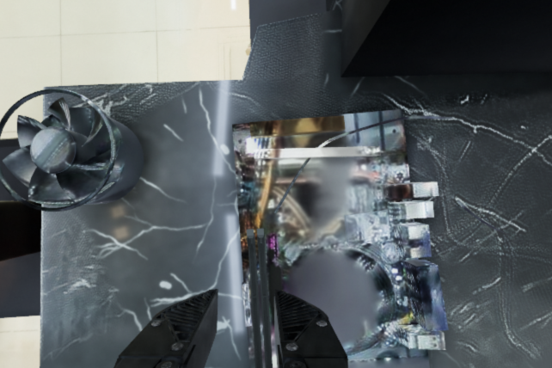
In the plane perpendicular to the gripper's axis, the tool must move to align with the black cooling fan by 5.9 inches to the left and 3.9 inches up.
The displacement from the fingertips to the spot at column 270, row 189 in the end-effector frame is 0.5 inches to the right, 3.1 inches up and 3.6 inches forward.
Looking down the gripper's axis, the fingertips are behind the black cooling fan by 1.4 inches.
